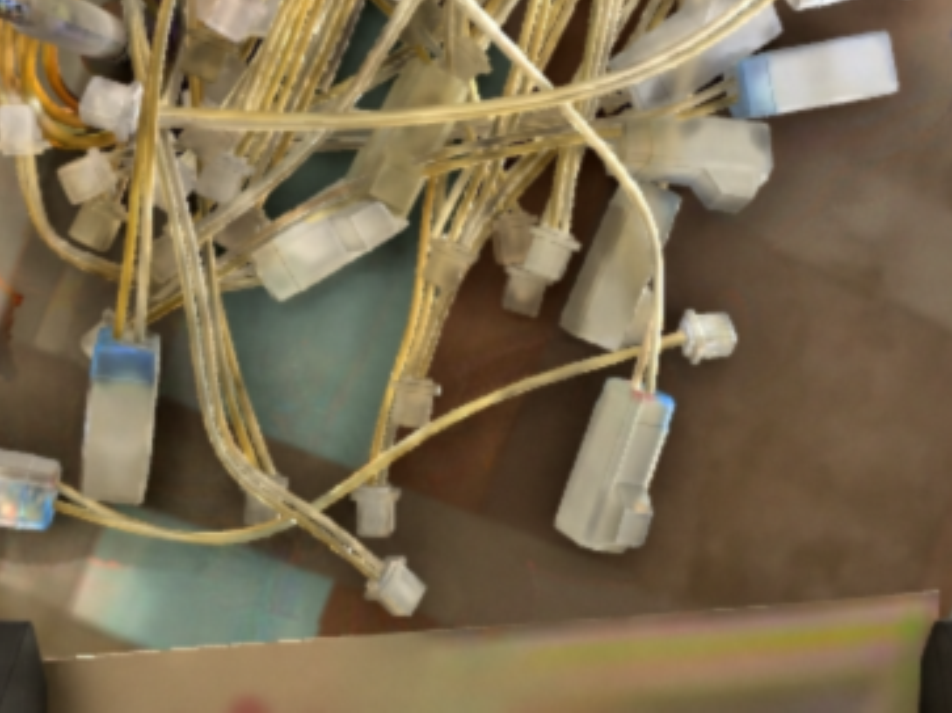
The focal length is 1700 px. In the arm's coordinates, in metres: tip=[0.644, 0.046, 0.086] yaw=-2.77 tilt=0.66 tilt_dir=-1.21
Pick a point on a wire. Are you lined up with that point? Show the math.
Wire: pixel (399, 588)
Going straight down, the gripper lands at: (419, 366)
Error right in the image ≈ -0.003 m
Error up in the image ≈ -0.035 m
Image right, in the arm's axes = (cos(yaw), sin(yaw)) = (cos(-2.77), sin(-2.77)) = (-0.932, -0.363)
Image up, in the arm's axes = (-sin(yaw), cos(yaw)) = (0.363, -0.932)
Move = error right × image right + error up × image up = -0.003 × (-0.932, -0.363) + (-0.035) × (0.363, -0.932) = (-0.010, 0.034) m
Target = tip + move = (0.644, 0.046) + (-0.010, 0.034) = (0.634, 0.080) m
Length of the move = √((-0.010)² + 0.034²) = 0.035 m
Lined up (within 0.02 m)? 0.035 ≥ 0.02, so no
